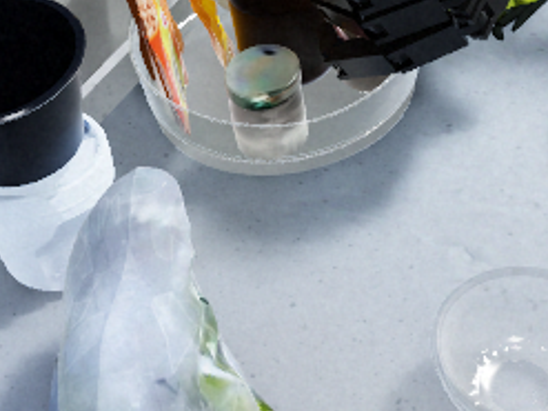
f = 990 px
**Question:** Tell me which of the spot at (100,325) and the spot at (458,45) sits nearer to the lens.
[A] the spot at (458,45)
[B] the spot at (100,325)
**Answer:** B

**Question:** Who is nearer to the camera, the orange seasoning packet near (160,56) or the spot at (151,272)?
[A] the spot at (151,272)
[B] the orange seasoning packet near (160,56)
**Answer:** A

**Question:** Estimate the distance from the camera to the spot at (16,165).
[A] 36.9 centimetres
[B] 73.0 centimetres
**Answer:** B

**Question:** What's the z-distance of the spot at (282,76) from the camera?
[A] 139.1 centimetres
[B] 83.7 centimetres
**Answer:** B

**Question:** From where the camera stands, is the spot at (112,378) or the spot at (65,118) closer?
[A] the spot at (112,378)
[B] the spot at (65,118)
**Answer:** A

